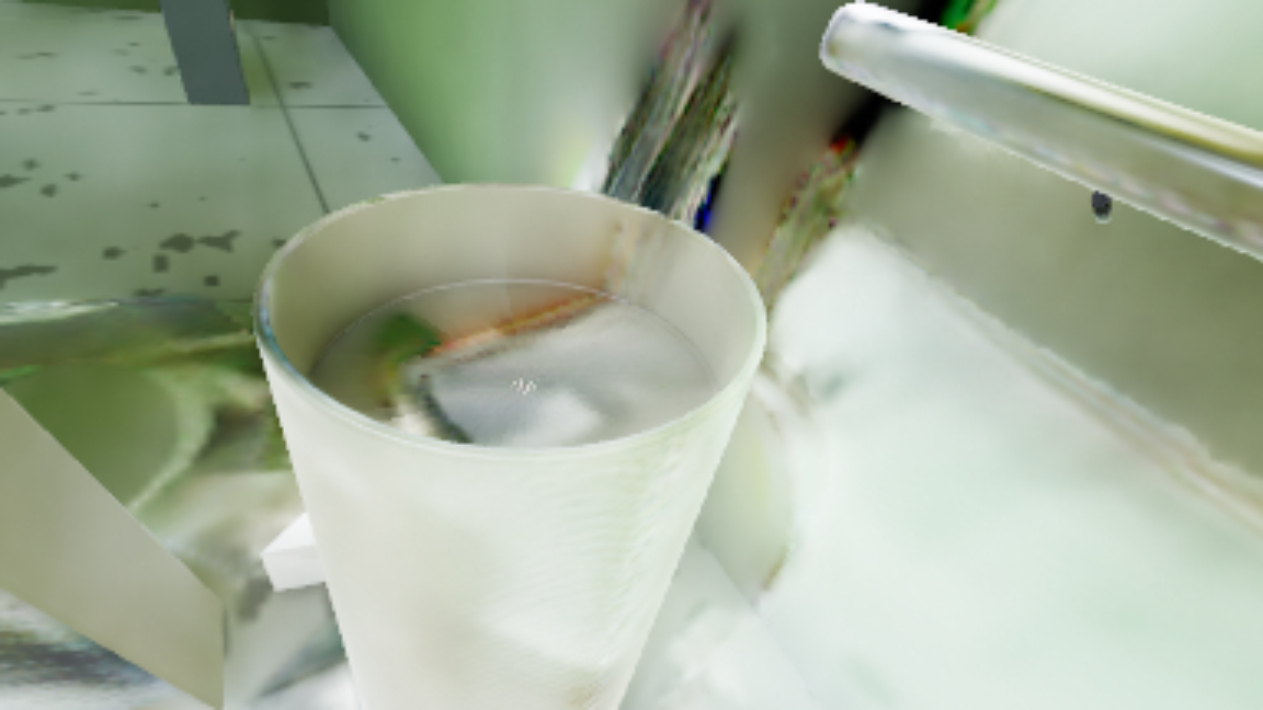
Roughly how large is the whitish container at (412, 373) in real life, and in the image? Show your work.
Actual size ≈ 13.0 cm
Opposite edges: (470, 184), (619, 703)
Size in pixels = sqrt((619 - 470)^2 + (703 - 184)^2) = 540 px
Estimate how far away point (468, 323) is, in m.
0.13
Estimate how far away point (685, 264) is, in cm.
12.9
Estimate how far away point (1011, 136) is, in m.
0.08
